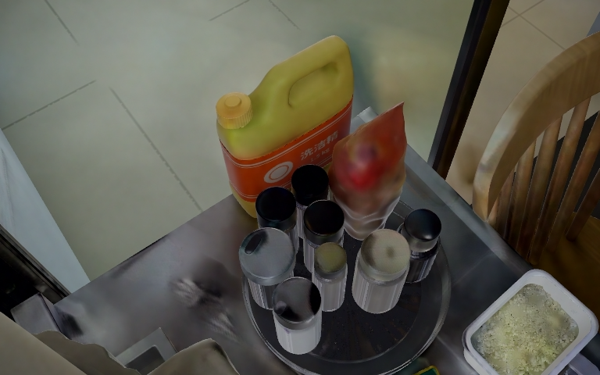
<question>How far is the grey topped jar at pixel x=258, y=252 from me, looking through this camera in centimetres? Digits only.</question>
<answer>54.2</answer>
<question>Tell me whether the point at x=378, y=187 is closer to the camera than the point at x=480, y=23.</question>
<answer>yes</answer>
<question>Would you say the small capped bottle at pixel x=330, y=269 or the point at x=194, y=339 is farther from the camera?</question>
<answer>point at x=194, y=339</answer>
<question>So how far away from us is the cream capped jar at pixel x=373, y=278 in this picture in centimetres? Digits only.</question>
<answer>54.1</answer>
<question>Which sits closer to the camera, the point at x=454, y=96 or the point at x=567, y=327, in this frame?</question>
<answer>point at x=567, y=327</answer>
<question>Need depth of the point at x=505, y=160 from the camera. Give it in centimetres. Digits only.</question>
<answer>61.1</answer>
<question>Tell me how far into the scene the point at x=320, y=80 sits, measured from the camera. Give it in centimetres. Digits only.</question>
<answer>58.2</answer>
